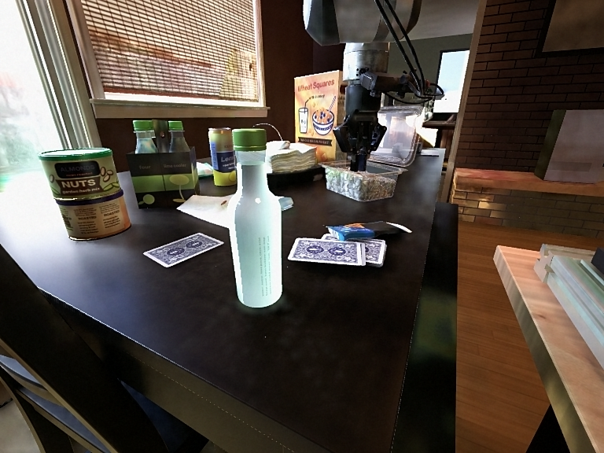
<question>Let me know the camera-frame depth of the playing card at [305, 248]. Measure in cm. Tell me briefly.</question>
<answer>Close to 35.6 cm.</answer>
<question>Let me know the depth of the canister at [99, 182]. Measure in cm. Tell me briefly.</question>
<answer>Close to 39.2 cm.</answer>
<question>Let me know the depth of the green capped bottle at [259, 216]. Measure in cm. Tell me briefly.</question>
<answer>Close to 22.8 cm.</answer>
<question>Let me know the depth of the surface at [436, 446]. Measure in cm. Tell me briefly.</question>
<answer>Close to 41.9 cm.</answer>
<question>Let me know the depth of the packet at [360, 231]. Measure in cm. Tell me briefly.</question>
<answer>Close to 39.1 cm.</answer>
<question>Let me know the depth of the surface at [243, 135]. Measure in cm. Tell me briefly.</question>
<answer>Close to 21.2 cm.</answer>
